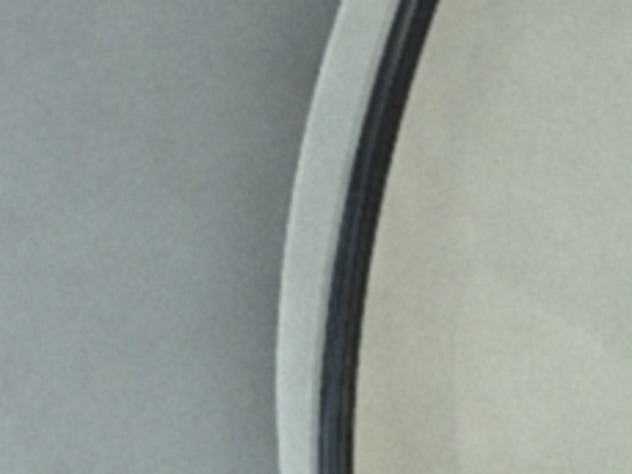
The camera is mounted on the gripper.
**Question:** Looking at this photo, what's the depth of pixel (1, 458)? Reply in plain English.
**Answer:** The estimated depth of pixel (1, 458) from the camera is 143 mm.

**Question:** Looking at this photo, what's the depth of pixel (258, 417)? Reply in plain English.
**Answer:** The estimated depth of pixel (258, 417) from the camera is 154 mm.

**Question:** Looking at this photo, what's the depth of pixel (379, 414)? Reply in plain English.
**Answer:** The estimated depth of pixel (379, 414) from the camera is 149 mm.

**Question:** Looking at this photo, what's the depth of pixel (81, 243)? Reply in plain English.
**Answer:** The estimated depth of pixel (81, 243) from the camera is 142 mm.

